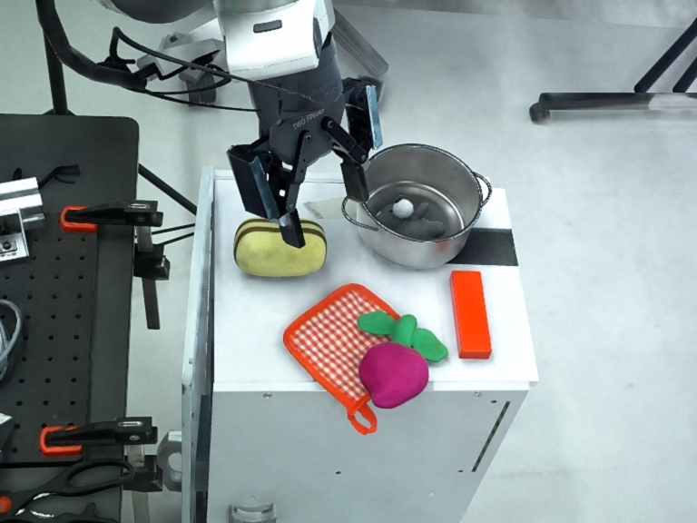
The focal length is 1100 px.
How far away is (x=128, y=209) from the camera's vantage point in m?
1.178

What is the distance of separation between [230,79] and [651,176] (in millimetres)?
1664

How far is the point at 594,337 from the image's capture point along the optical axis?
6.764 ft

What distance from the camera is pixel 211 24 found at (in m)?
0.885

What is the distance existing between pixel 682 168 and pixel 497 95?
425 millimetres

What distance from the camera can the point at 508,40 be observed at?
2521 millimetres

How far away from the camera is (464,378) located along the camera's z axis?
101.1 centimetres

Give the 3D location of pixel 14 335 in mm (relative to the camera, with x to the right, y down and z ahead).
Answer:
(-328, 73, 1080)

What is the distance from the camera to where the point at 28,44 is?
2327 mm

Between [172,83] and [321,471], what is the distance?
1372 mm

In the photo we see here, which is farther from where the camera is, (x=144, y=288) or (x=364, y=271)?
(x=144, y=288)

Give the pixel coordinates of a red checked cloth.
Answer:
[328,342]

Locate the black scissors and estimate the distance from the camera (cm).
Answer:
(8, 504), 100.4 cm

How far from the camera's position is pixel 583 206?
225.0 centimetres

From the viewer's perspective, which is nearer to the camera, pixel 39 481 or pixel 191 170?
pixel 39 481

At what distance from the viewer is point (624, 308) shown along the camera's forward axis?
2.110m

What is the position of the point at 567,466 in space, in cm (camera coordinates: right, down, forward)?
(37.8, 35.3, 189.5)

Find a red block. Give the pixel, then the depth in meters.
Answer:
[464, 314], 1.034 meters

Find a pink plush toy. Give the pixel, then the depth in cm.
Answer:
(393,362), 95.6 cm

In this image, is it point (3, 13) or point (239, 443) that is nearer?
point (239, 443)

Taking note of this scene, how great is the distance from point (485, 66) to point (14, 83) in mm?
1014
